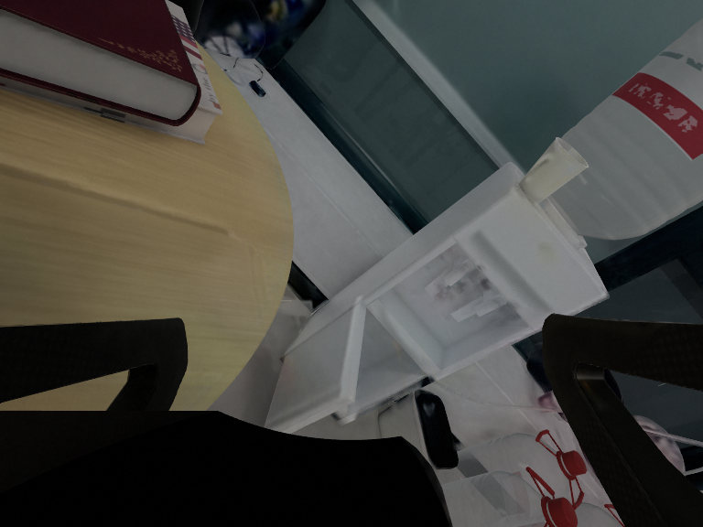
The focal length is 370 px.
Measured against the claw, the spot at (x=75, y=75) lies left.
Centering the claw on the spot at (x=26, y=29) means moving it 17.9 cm left and 11.4 cm up.
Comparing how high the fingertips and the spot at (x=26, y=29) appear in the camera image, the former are lower.
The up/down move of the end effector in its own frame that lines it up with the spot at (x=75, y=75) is 9.7 cm up.
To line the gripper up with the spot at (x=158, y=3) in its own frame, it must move 16.5 cm up.
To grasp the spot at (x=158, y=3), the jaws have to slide left.
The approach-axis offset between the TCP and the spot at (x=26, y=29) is 13.6 cm.
